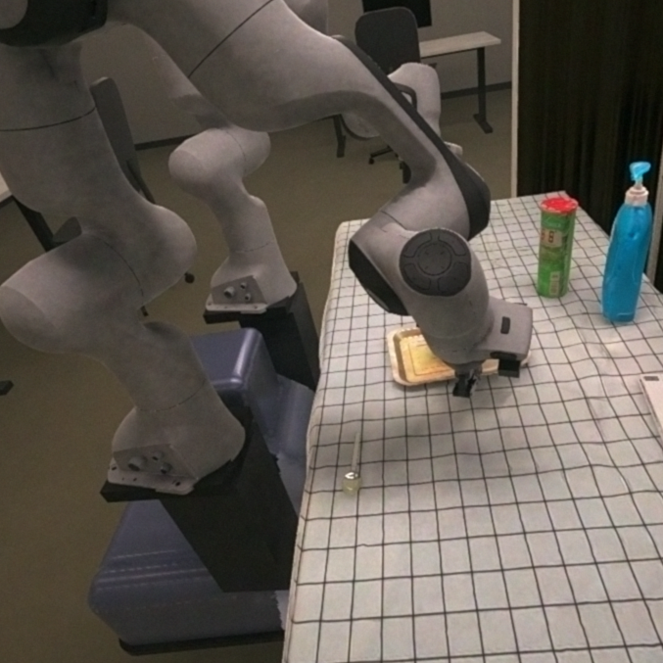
distance the green chips can at (559, 265) and the spot at pixel (182, 526)
87.0 cm
distance the blue pump bottle at (627, 245) and the spot at pixel (517, 305)
40.2 cm
distance the spot at pixel (653, 190) and the spot at pixel (238, 239)
127.3 cm
distance the spot at pixel (136, 574) and the spot at pixel (450, 293)
99.9 cm
Depth estimate for the green chips can at (559, 265), please.
97.4 cm
Say which is nearer to the lens: the spot at pixel (450, 293) or the blue pump bottle at (627, 245).
the spot at pixel (450, 293)
